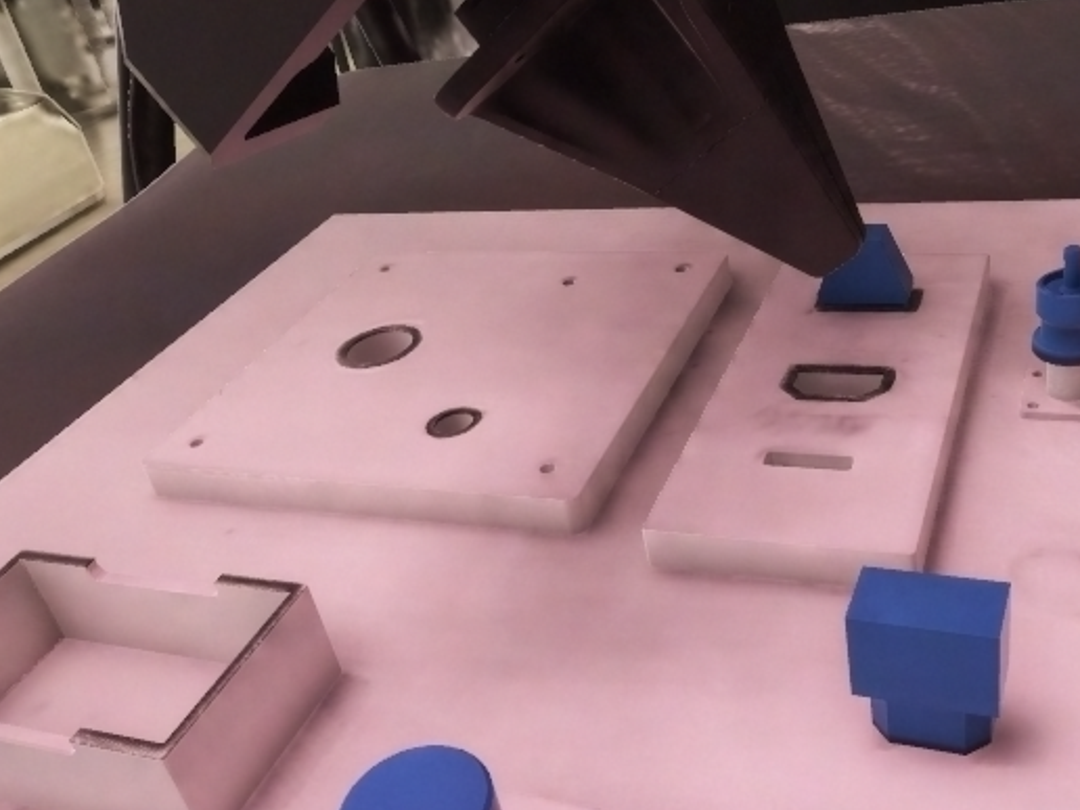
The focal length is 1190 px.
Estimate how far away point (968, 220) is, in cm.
32.4
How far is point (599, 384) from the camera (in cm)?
26.6
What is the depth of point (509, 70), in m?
0.20
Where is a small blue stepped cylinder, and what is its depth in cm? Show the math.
Position in the image: (1078, 298)
Endpoints: (1070, 245), (1070, 366)
Apparent size = 366 − 245 = 121 px
True size ≈ 2.3 cm
Distance from the camera = focal length × true size / apparent size = 1190 × 2.3 / 121 = 22.6 cm
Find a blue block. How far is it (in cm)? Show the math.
Position in the image: (919, 670)
Endpoints: (847, 653), (1008, 671)
Apparent size = √((1008 − 847)² + (671 − 653)²) = 162 px
True size ≈ 2.2 cm
Distance from the camera = focal length × true size / apparent size = 1190 × 2.2 / 162 = 16.2 cm
